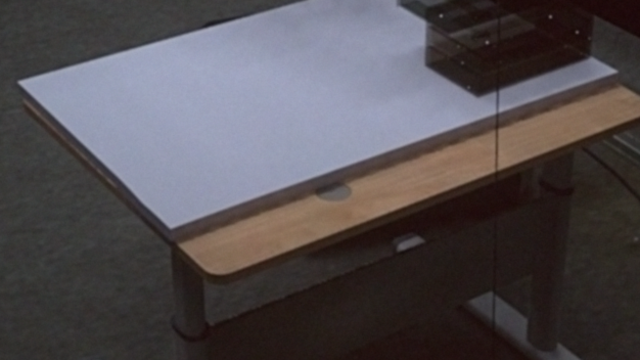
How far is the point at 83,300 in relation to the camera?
9.504 ft

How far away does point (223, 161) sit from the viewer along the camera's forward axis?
2.175 meters

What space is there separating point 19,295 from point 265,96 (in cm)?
83.0

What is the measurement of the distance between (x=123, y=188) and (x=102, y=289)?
0.828m

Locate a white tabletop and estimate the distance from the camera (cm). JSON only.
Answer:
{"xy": [260, 102], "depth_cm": 232.2}

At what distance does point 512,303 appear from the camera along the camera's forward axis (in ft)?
9.469

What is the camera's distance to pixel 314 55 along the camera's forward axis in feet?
8.060

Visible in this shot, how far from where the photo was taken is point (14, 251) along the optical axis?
303.8 centimetres

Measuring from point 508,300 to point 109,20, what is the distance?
1.520 metres

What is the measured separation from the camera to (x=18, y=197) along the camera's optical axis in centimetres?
320.8

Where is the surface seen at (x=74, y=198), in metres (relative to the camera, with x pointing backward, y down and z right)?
(-3.204, 0.040, -0.517)

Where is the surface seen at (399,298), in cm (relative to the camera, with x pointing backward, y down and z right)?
(-242.1, 18.8, 12.6)

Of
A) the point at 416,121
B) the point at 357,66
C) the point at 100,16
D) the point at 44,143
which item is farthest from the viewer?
the point at 100,16

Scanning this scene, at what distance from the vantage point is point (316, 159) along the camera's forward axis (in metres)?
2.179

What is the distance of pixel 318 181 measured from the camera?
2145 mm

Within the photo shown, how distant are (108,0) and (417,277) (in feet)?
6.170

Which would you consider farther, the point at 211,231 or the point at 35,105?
the point at 35,105

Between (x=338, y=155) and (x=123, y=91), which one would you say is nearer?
(x=338, y=155)
